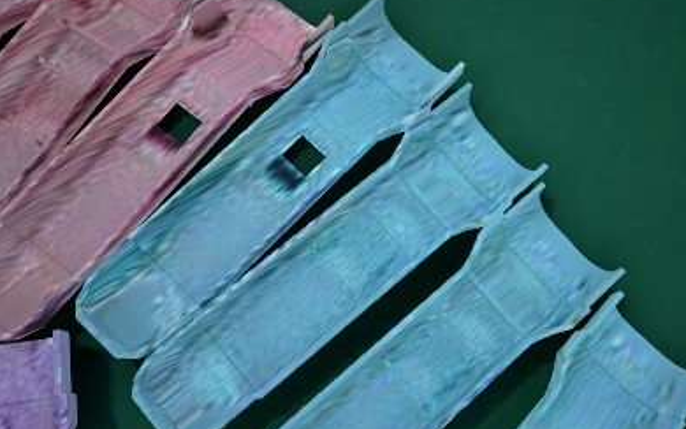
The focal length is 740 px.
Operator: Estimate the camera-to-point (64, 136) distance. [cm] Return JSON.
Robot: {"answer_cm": 15.0}
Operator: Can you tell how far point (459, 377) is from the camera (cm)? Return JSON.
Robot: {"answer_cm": 14.5}
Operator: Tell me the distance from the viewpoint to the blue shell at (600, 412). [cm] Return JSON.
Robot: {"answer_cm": 14.6}
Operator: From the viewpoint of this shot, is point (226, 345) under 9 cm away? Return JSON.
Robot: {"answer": false}
